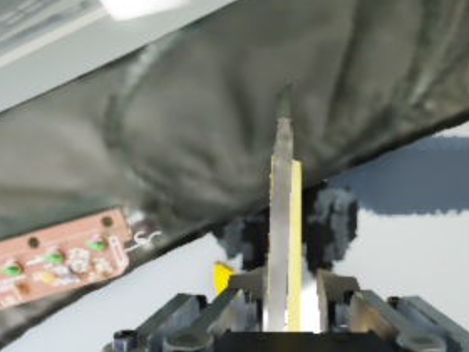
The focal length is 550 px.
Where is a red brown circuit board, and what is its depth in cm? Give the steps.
Location: (15, 275)
Opposite edges: (50, 227), (68, 289)
Apparent size = √((68 − 50)² + (289 − 227)²) = 65 px
Physical size ≈ 2.6 cm
Distance from the camera = focal length × physical size / apparent size = 550 × 2.6 / 65 = 22.0 cm
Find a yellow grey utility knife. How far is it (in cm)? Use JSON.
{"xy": [288, 269], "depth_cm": 22.6}
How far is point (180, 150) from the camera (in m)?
0.23
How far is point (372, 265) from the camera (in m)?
0.24
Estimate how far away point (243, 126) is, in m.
0.23
